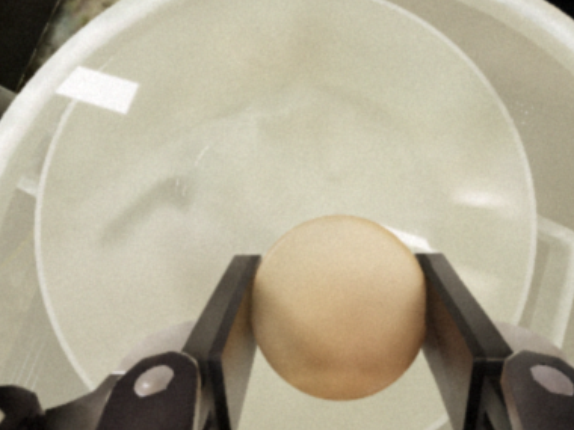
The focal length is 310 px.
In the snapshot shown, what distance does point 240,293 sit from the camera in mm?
72

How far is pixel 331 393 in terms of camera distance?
0.248 feet

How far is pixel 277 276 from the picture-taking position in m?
0.079

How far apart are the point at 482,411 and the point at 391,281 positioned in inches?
1.16

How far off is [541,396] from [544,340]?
0.072ft

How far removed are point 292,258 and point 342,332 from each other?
0.021 metres

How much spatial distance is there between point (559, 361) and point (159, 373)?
0.060 m

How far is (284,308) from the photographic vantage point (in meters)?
0.078

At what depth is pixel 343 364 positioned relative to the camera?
75 millimetres

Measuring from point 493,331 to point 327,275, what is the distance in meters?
0.036

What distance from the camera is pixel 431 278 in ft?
0.235

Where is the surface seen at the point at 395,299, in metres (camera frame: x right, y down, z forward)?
(0.028, 0.020, 0.074)

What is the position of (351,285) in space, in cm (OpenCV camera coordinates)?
(1.7, 1.7, 7.6)

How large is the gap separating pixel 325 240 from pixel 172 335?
0.124 ft

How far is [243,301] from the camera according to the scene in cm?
7.2

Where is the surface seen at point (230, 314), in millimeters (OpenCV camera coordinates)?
(-10, 19, 66)

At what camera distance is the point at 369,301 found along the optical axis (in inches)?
2.95

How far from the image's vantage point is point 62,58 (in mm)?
112
